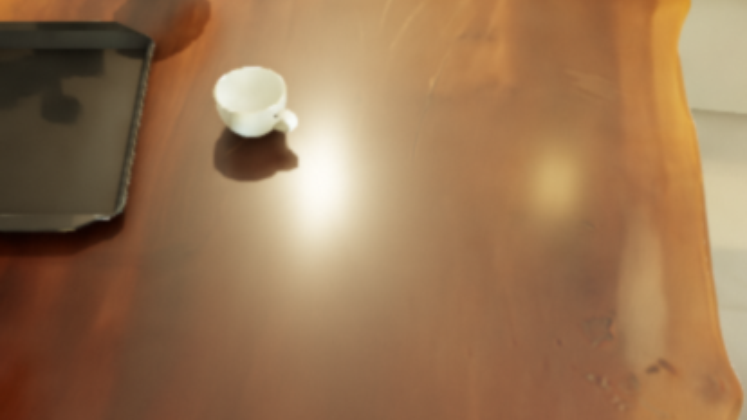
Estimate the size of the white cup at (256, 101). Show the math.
Actual size ≈ 10.3 cm
Edge pixels: (220, 114), (286, 92)
Apparent size = √((286 − 220)² + (114 − 92)²) = 70 px
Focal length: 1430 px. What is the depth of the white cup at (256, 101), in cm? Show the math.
Depth = focal length × actual size / apparent size = 1430 × 10.3 / 70 = 210.4 cm
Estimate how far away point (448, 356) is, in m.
1.80
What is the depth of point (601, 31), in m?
2.27
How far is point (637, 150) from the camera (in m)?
2.08
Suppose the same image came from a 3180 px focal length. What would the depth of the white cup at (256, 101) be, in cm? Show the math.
Depth = focal length × actual size / apparent size = 3180 × 10.3 / 70 = 467.9 cm
